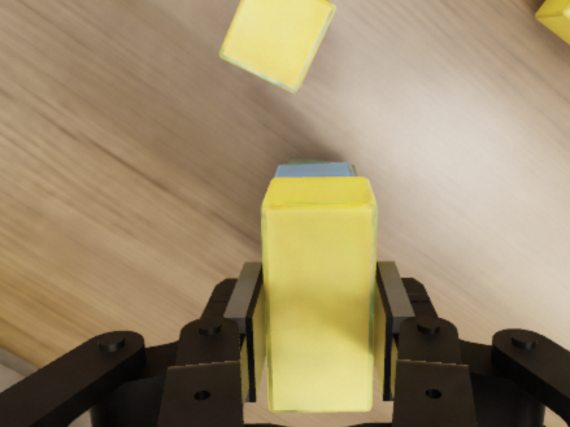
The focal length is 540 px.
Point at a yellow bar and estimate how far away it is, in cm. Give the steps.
Location: (308, 265)
Edge pixels: (319, 177), (319, 412)
Size in pixels = 412 − 177 = 235 px
True size ≈ 6.5 cm
Depth = focal length × true size ÷ size in pixels = 540 × 6.5 ÷ 235 = 14.9 cm
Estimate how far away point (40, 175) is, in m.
0.245
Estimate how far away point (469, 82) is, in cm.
23.6
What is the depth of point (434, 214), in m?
0.254
